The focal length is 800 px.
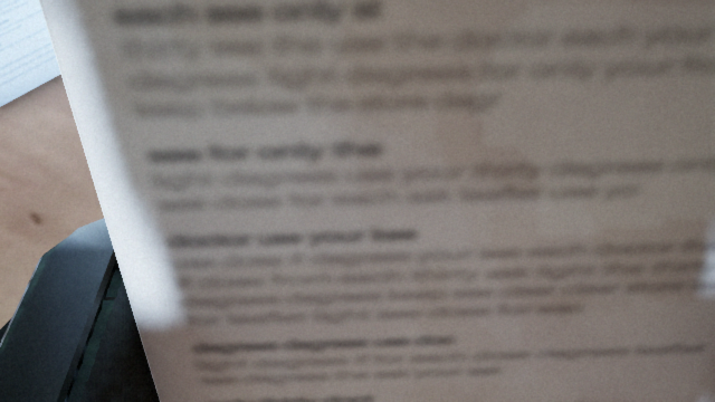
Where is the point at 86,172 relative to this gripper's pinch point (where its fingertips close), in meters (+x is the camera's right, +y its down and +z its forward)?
(-0.130, -0.014, 0.250)

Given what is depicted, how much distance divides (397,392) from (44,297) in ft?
0.122

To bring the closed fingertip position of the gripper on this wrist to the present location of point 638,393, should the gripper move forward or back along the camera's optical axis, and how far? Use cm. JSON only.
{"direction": "back", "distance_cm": 2.2}

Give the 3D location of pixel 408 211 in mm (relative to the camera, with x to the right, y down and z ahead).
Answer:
(4, 1, 68)

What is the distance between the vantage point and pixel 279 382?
0.084 m

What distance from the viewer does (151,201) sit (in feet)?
0.219

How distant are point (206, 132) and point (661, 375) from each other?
55 mm

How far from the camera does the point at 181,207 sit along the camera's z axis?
0.220 feet

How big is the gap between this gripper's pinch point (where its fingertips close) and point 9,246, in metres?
0.263

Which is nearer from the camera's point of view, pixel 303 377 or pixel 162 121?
pixel 162 121

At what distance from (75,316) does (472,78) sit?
0.039 meters

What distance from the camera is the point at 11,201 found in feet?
1.133

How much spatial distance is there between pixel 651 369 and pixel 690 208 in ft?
0.075

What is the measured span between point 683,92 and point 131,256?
48 mm

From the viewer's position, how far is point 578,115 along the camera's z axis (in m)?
0.062

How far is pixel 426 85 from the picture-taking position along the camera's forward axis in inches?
2.36

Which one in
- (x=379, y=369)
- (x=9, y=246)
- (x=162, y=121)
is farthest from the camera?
(x=9, y=246)

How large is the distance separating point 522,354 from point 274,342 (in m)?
0.025

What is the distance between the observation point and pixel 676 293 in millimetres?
76

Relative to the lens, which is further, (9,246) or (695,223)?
(9,246)

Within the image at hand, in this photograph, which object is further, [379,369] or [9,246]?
[9,246]

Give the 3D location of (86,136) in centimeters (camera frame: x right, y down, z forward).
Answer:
(-2.1, -0.5, 6.2)

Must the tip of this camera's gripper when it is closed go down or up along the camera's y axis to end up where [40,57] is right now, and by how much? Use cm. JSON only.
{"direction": "up", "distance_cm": 7.4}

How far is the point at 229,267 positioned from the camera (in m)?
0.072

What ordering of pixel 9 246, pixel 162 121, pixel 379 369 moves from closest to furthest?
pixel 162 121, pixel 379 369, pixel 9 246

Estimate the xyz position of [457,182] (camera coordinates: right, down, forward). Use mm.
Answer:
(8, -2, 66)

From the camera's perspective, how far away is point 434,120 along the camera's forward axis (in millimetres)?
62
